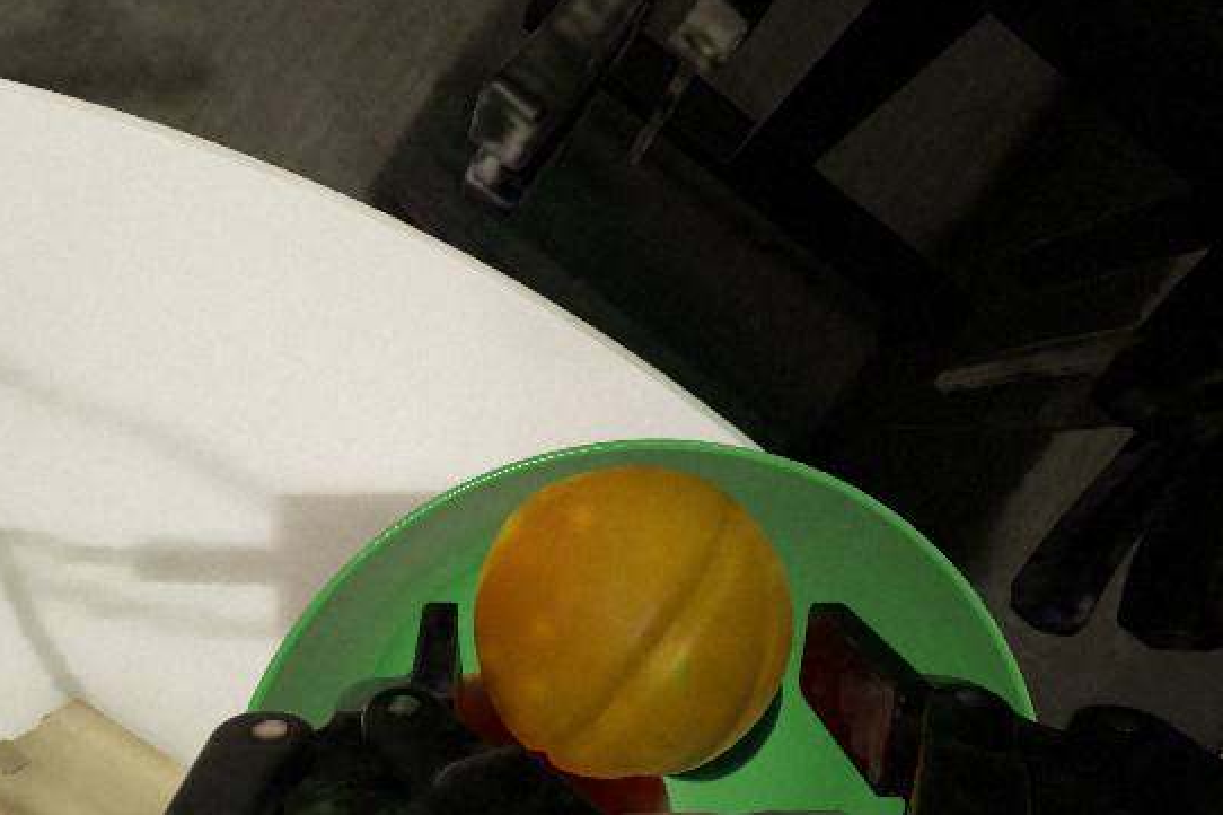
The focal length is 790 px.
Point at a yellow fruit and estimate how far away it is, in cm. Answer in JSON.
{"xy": [632, 612], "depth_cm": 12.6}
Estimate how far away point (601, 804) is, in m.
0.144
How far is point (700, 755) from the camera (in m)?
0.138
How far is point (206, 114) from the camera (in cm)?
90.0
